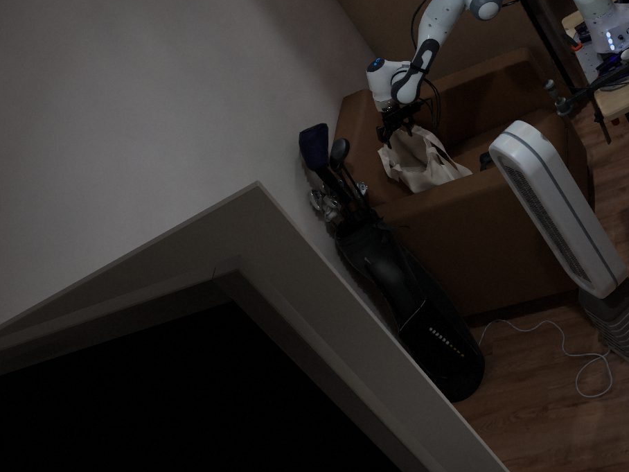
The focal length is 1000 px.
1. Along the viewing direction, how far away is the wood club located at 339,155?
3.53 m
2. depth of the golf bag located at 392,272
3.64 m
3. How far off is point 450,176 from whoever took this picture?
3.81 m
4. How far apart are the golf bag located at 392,272 and the wood club located at 339,155 in real space, point to point?
0.48 m
5. If I'm looking through this camera, how far away is point 360,180?
3.72 m
